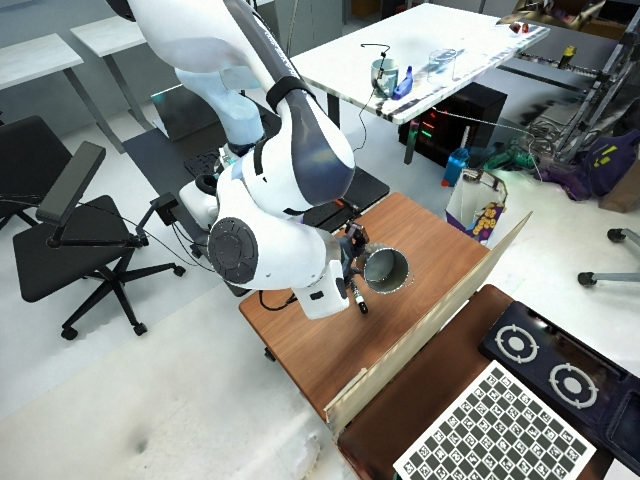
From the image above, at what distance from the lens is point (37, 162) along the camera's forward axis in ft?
4.414

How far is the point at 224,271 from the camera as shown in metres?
0.328

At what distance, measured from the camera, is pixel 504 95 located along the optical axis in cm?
185.9

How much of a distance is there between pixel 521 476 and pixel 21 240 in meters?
1.974

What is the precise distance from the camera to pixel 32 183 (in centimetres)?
137.9

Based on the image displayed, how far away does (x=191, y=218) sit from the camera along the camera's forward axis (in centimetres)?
101.8

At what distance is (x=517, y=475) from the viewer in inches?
21.34

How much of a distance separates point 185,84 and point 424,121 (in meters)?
1.800

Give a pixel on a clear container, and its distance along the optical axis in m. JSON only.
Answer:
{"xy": [442, 78], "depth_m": 1.261}

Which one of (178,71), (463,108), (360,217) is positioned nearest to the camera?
(178,71)

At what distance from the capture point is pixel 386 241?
0.875m

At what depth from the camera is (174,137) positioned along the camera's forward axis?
1304 mm

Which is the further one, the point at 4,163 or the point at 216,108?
the point at 4,163

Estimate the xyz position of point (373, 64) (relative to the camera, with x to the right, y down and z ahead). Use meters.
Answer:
(0.213, -0.700, 1.245)

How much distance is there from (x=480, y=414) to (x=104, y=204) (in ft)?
5.726

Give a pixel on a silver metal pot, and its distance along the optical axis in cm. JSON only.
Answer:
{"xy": [394, 272], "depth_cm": 69.0}

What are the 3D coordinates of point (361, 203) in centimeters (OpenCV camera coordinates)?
(13.3, -11.7, 100.2)

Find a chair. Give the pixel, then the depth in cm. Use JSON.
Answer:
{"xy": [37, 277], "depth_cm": 128.9}

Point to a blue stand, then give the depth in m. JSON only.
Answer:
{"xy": [407, 85], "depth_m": 1.237}

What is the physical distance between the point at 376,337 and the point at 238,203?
19.57 inches

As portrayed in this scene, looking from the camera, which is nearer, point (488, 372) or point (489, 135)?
point (488, 372)
